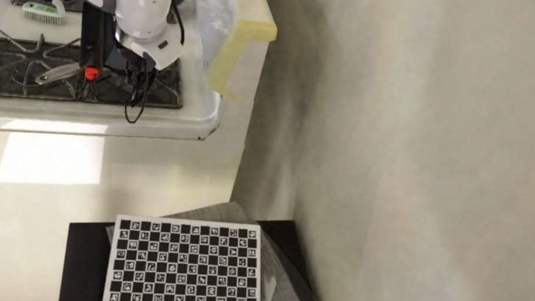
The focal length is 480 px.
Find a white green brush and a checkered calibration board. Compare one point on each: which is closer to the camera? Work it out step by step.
White green brush: at (60, 15), depth ~ 125.7 cm
Checkered calibration board: at (150, 259), depth ~ 94.5 cm
Compare the depths: 94.5 < 125.7
Closer: checkered calibration board
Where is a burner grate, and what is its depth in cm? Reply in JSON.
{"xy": [8, 38], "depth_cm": 112.0}
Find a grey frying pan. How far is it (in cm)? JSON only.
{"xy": [65, 71], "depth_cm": 94.1}
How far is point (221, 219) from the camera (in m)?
1.11
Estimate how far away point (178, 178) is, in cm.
116.8
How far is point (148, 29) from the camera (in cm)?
83.7
